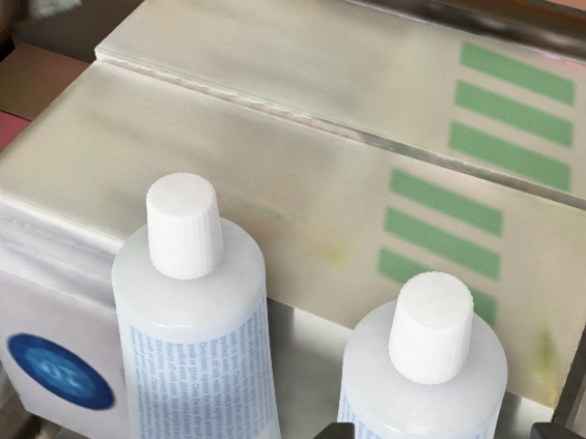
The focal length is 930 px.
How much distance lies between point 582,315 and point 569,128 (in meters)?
0.076

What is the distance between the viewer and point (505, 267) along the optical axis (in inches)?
10.03

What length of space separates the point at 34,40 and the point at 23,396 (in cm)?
18.9

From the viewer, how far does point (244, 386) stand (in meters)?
0.246

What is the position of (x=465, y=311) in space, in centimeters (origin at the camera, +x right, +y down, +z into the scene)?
(3.4, 1.8, 18.2)

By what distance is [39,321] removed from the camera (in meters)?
0.286

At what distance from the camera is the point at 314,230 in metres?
0.267

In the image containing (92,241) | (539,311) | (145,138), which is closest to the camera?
(539,311)

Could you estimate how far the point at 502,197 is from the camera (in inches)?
10.79

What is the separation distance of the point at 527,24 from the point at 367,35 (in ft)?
0.182

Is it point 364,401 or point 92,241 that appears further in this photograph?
point 92,241

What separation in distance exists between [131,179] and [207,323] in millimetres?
81

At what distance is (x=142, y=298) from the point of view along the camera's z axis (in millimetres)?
219

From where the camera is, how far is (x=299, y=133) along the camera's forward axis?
29.7cm

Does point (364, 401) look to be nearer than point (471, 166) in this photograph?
Yes

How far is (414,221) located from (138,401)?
9.2 centimetres

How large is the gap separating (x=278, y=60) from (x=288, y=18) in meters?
0.025

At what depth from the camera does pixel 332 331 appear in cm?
24.7

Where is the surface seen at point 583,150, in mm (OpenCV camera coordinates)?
(91, -22, 287)

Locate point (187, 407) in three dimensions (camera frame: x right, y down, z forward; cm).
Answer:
(-2.8, 4.9, 24.4)

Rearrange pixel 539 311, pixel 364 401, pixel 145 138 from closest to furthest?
pixel 364 401
pixel 539 311
pixel 145 138

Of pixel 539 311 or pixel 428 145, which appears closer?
pixel 539 311

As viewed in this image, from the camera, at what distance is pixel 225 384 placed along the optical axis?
0.784 ft
